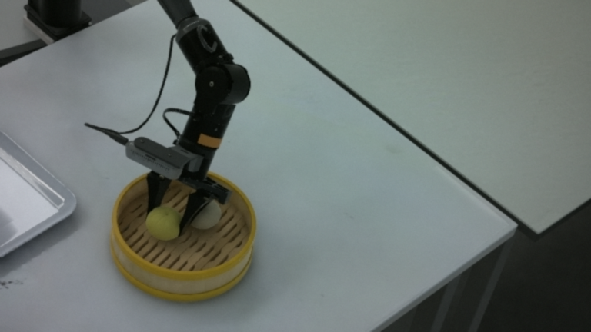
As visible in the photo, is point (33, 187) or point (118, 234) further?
point (33, 187)

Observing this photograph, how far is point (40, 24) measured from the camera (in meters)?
2.12

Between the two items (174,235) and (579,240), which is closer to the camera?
(174,235)

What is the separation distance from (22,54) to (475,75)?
810 mm

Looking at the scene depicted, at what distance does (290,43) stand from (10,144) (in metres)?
0.57

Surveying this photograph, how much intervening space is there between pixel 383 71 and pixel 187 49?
547mm

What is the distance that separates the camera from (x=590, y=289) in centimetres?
287.1

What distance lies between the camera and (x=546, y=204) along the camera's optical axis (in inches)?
78.58

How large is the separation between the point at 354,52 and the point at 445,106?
7.79 inches

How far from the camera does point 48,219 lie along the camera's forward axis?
180.3 centimetres

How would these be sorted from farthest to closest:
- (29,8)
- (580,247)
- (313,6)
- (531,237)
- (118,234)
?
(580,247)
(313,6)
(29,8)
(531,237)
(118,234)

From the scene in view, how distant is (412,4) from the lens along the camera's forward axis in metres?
2.32

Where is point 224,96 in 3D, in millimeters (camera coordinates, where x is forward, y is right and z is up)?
(1692, -99, 97)

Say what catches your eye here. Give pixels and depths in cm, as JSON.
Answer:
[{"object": "yellow steamed bun", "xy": [166, 229], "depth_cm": 174.9}, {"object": "beige steamed bun", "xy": [210, 210], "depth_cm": 178.5}]

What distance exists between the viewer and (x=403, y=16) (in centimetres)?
229.1

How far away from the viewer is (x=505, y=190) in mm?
2006

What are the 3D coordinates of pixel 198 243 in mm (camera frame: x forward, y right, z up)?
(1788, -144, -114)

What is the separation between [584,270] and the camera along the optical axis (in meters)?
2.91
